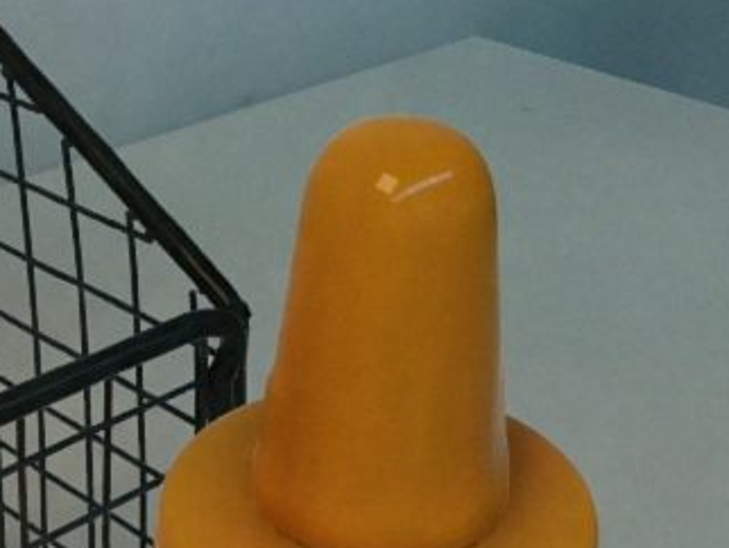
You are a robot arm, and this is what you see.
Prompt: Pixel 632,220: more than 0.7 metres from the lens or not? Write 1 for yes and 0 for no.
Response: 0

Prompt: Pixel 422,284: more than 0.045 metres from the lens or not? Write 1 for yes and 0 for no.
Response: 1

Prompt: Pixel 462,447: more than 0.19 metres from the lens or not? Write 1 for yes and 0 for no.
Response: 0

